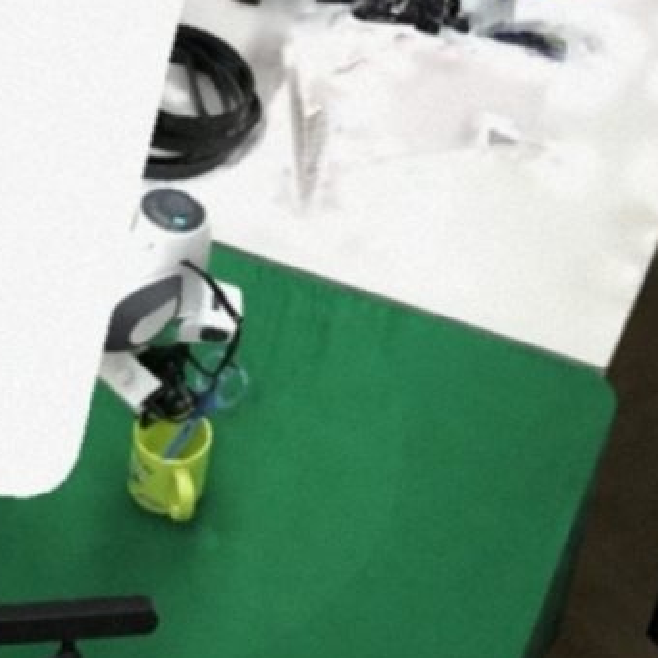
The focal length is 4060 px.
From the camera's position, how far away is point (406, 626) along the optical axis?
4457mm

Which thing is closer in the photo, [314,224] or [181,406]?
[181,406]

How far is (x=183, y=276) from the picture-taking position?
4.24 m

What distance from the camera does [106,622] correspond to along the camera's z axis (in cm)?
395.7

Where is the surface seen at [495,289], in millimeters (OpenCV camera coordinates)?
(198, -47, 4833)

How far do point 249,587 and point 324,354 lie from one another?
35.7 cm

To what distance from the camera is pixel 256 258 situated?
15.849 ft

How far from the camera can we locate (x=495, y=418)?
4.67m

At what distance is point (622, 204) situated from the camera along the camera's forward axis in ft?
16.24

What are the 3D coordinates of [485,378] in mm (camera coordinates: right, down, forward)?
(181, 57, 4706)

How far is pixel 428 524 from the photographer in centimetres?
455.4

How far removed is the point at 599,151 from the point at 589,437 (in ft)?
1.59

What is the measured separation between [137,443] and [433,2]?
87.8 cm

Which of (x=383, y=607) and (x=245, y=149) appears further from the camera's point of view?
(x=245, y=149)

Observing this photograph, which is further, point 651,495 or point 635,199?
point 651,495

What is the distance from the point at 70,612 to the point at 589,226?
119.2 cm

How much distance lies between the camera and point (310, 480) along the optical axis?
4576 mm

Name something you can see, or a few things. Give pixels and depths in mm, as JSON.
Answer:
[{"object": "black looped band", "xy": [191, 127], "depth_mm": 4833}]
